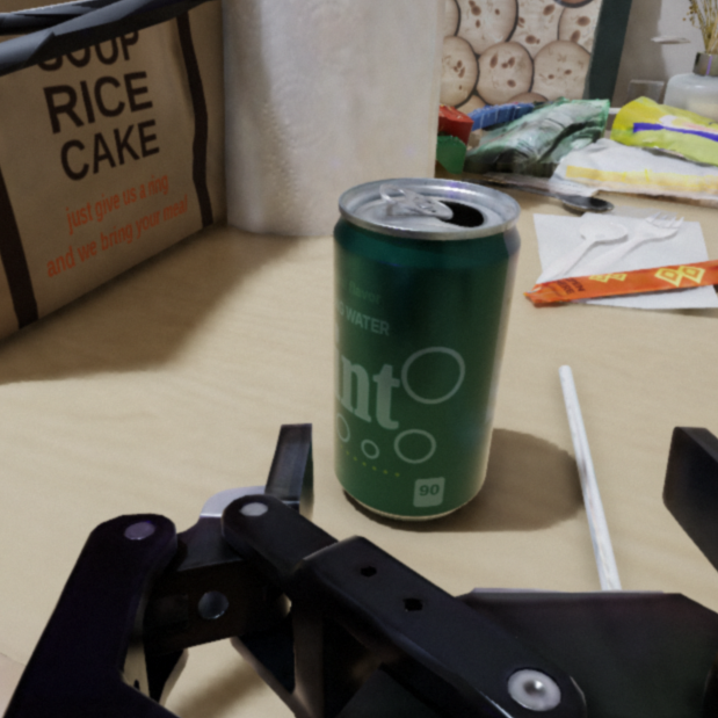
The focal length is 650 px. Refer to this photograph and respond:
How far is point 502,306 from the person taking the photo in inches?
7.53

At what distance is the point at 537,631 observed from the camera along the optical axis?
89mm

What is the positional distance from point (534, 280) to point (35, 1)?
30.7 centimetres

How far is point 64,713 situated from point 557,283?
0.368 meters

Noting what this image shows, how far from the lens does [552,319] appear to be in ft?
1.200

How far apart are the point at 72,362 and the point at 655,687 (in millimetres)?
295

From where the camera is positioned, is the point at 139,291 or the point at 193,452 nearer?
the point at 193,452

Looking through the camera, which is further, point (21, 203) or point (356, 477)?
point (21, 203)

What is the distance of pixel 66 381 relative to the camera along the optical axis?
0.300 m

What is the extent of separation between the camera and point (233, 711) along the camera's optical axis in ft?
0.548

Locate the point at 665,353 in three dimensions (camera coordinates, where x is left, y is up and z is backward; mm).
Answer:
(-157, 3, -335)

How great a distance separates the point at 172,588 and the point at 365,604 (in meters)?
0.039

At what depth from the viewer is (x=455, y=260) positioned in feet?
0.572

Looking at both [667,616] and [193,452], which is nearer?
[667,616]

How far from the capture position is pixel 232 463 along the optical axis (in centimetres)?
25.2

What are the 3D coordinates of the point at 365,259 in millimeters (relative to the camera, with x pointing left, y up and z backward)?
(-2, 28, -180)

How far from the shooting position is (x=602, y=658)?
8.4cm

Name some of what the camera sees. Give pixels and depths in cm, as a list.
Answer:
- white plastic spoon (550, 275): 41.2 cm
- green pack (575, 118): 64.1 cm
- white straw (567, 381): 29.8 cm
- blue sweet packet (516, 113): 69.3 cm
- green can (413, 348): 18.7 cm
- yellow plastic pack (698, 137): 59.1 cm
